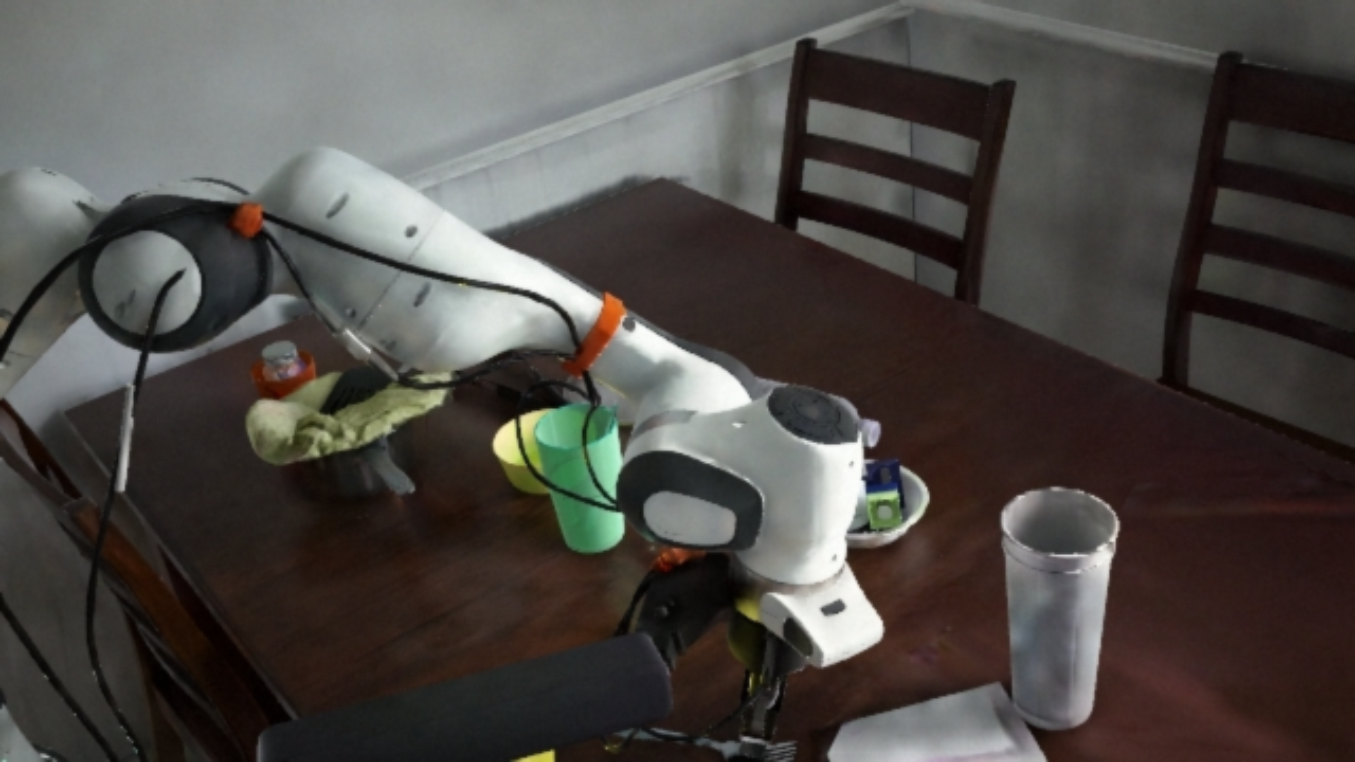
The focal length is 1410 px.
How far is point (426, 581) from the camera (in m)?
1.480
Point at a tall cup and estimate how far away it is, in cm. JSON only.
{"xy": [1076, 534], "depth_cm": 117.6}
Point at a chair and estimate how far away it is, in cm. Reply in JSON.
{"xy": [1254, 98], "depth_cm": 197.9}
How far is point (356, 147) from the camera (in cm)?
203.3
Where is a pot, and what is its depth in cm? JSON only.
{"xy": [350, 481], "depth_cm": 160.5}
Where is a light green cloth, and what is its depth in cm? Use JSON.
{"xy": [291, 428], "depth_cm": 159.3}
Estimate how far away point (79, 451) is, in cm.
194.6
